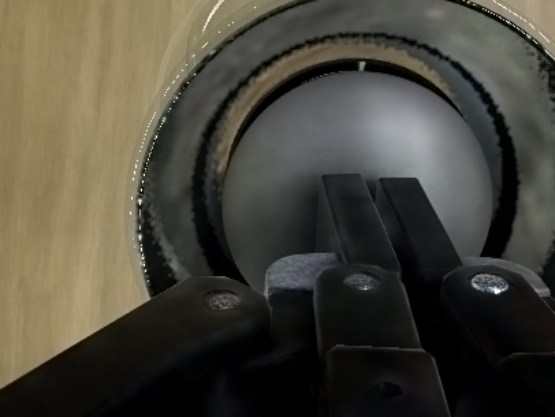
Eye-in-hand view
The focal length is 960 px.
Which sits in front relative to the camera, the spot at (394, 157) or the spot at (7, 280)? The spot at (394, 157).
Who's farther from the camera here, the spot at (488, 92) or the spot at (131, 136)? The spot at (131, 136).
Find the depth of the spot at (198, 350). 11.3cm.
